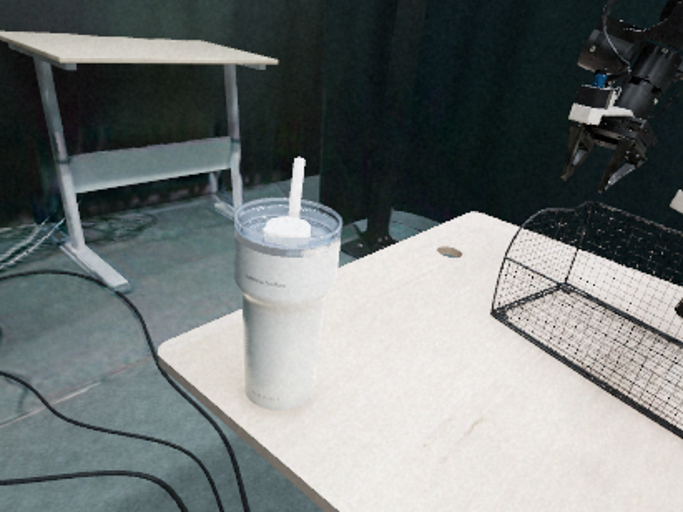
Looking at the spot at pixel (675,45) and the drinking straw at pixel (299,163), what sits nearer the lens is the drinking straw at pixel (299,163).
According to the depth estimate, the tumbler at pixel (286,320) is 47.3 centimetres from the camera.
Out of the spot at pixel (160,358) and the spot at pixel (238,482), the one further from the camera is the spot at pixel (238,482).
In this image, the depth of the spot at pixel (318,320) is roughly 49.8 centimetres.
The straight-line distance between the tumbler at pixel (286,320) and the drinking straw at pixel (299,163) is 15.4 centimetres.
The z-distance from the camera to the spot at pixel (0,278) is 178.1 centimetres.
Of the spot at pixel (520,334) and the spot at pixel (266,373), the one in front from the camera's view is the spot at pixel (266,373).
